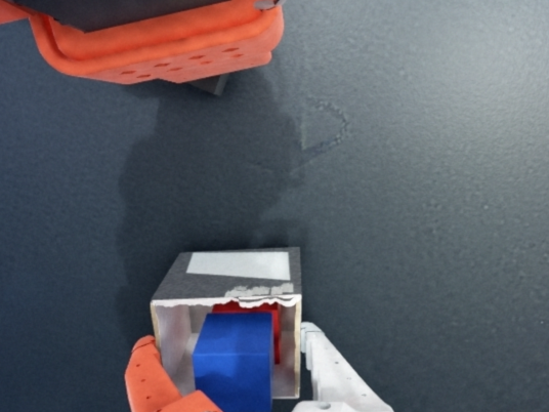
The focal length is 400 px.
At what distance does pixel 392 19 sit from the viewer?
0.618ft

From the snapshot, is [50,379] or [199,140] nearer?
[199,140]

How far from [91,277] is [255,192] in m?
0.10

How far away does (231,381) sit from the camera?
0.525ft

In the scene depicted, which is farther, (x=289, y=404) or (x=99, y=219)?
(x=289, y=404)

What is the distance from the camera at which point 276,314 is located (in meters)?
0.18

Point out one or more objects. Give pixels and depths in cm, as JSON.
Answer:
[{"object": "blue cube", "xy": [225, 351], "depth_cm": 15.8}]

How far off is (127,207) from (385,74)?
14.9 cm

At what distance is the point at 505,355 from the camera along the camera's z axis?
0.23 m

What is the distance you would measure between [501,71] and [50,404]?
1.012 ft

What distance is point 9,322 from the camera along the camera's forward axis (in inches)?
9.22

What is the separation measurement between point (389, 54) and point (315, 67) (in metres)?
0.04

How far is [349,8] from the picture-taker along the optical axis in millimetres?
188

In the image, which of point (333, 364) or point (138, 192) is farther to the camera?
point (138, 192)

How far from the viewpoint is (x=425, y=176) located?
0.20m

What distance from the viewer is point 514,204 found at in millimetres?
206

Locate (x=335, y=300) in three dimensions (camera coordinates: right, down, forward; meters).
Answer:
(0.034, 0.052, 0.223)

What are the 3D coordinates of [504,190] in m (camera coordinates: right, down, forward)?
(0.120, -0.008, 0.205)
